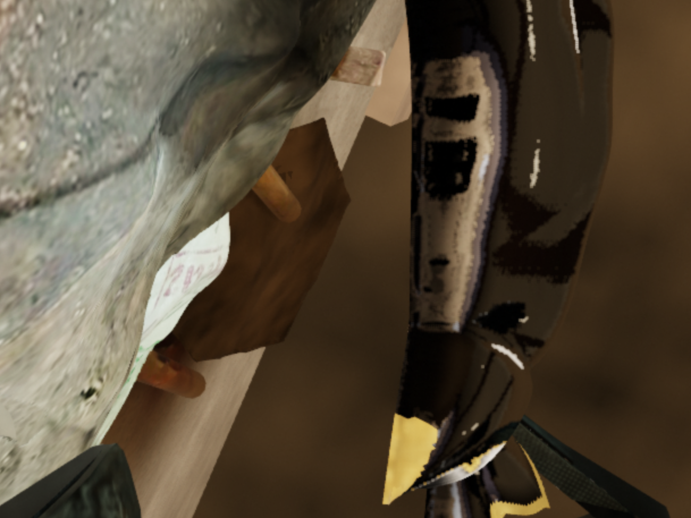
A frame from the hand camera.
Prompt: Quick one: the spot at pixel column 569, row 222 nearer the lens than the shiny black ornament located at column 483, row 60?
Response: no

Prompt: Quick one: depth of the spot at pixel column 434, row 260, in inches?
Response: 5.5 in

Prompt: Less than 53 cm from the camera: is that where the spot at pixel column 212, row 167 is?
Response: yes

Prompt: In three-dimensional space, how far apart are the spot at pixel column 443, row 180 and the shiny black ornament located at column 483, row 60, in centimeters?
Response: 2.0 cm

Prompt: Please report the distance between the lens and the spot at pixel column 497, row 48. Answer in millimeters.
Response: 124 mm

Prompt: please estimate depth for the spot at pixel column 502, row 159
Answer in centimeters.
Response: 13.5 cm

